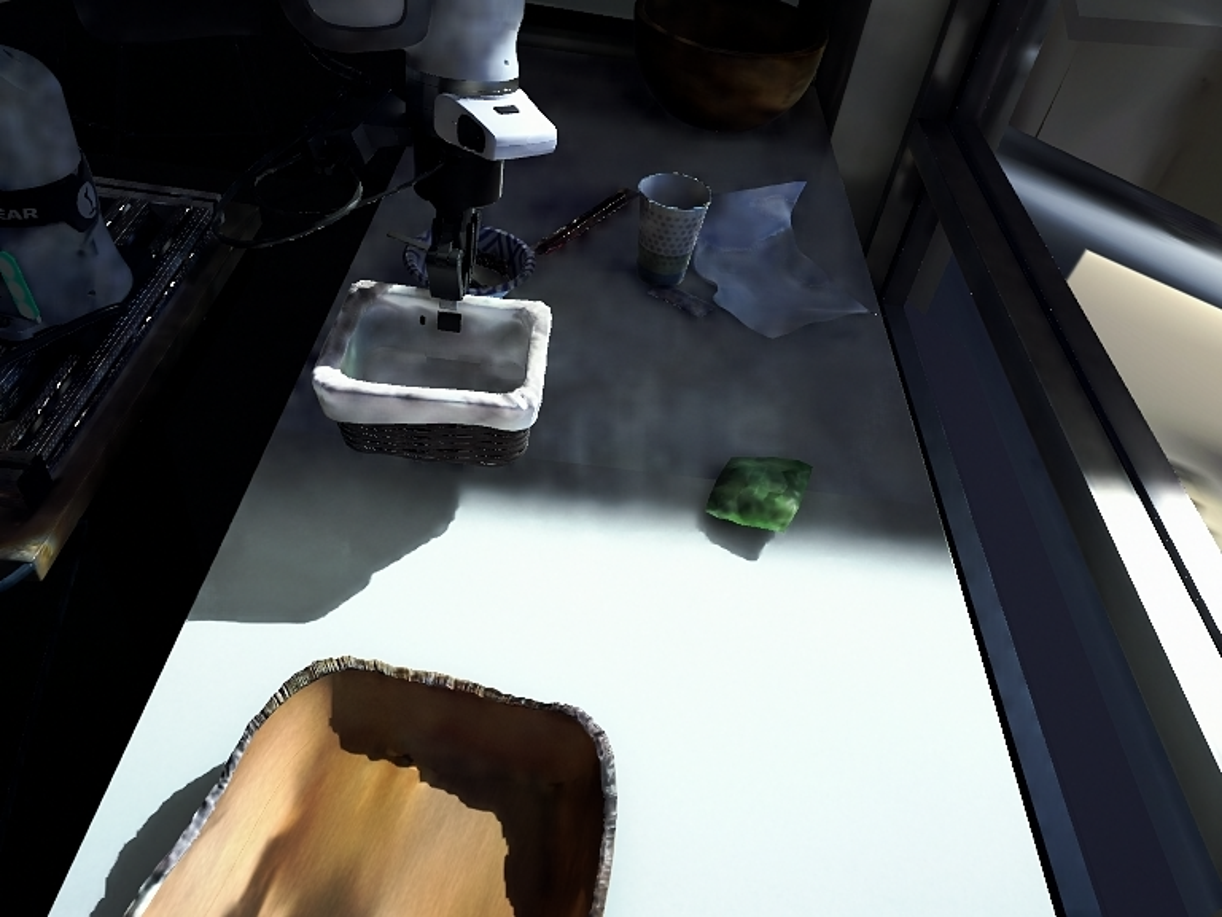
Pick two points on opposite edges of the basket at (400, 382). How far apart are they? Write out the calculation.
Actual size ≈ 18.4 cm
Edge pixels: (316, 361), (542, 388)
Size in the image = √((542 - 316)² + (388 - 361)²) = 228 px
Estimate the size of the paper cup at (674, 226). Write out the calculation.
Actual size ≈ 13.2 cm
Edge pixels: (673, 284), (675, 173)
Size in the image = √((675 - 673)² + (284 - 173)²) = 111 px
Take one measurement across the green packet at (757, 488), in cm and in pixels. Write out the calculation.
Actual size ≈ 8.4 cm
Edge pixels: (718, 477), (801, 501)
Size in the image = √((801 - 718)² + (501 - 477)²) = 86 px
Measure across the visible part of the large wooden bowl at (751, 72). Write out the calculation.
Actual size ≈ 27.3 cm
Edge pixels: (638, 66), (817, 66)
Size in the image = 817 - 638 = 179 px
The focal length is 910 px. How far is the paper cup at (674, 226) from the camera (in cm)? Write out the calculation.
Depth = focal length × actual size / size in the image = 910 × 13.2 / 111 = 108.2 cm
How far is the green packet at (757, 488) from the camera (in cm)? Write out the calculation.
Depth = focal length × actual size / size in the image = 910 × 8.4 / 86 = 88.9 cm
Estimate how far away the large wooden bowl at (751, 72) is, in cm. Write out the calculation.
Depth = focal length × actual size / size in the image = 910 × 27.3 / 179 = 138.8 cm
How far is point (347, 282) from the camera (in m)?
1.058
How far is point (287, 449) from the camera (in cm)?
85.5
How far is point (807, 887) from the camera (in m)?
0.620
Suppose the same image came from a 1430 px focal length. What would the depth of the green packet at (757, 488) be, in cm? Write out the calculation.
Depth = focal length × actual size / size in the image = 1430 × 8.4 / 86 = 139.7 cm
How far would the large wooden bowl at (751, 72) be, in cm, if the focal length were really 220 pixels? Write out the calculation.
Depth = focal length × actual size / size in the image = 220 × 27.3 / 179 = 33.6 cm
